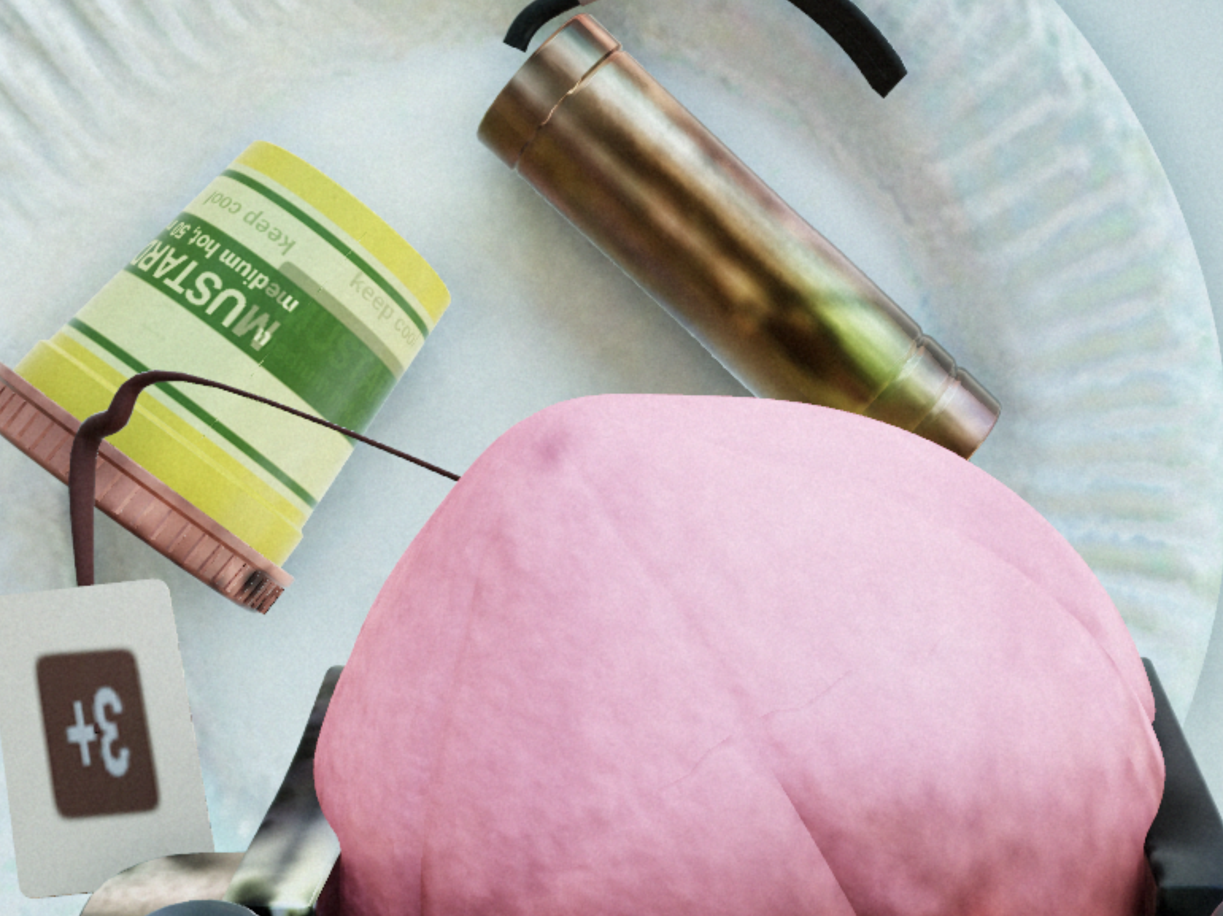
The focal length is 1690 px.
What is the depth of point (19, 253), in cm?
25.5
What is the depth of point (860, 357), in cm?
25.4
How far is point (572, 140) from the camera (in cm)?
24.9
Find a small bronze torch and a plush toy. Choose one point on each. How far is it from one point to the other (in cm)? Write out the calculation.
Small bronze torch: pixel (790, 292), depth ≈ 25.3 cm
Plush toy: pixel (601, 835), depth ≈ 12.0 cm
Offset in the image plane ≈ 5.9 cm
Depth offset = 25.3 - 12.0 = 13.3 cm
Straight-line distance = √(offset in the image plane² + depth offset²) = √(5.9² + 13.3²) = 14.5 cm
